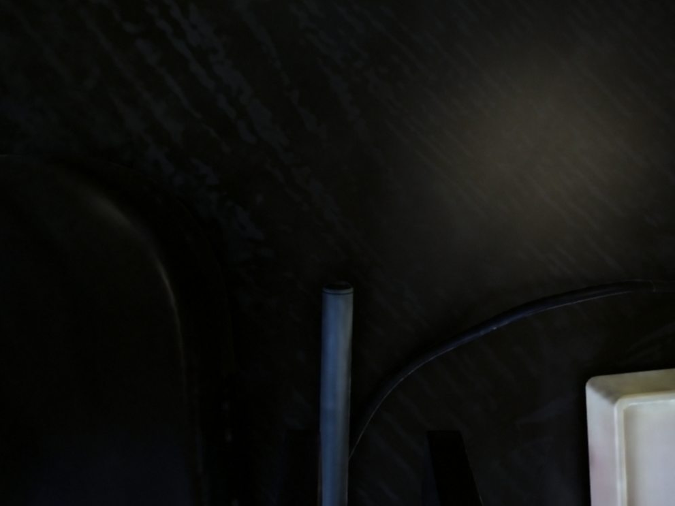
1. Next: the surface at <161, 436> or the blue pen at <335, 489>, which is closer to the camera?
The surface at <161, 436>, it seems.
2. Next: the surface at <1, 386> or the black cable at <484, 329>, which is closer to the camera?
The surface at <1, 386>, it seems.
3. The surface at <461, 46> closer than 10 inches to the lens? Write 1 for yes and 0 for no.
1
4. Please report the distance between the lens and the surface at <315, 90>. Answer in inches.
Roughly 6.5 inches from the viewpoint.
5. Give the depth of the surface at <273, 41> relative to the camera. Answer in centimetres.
That's 16.3 centimetres.
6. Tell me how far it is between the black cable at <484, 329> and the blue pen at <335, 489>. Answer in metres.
I get 0.068 metres.
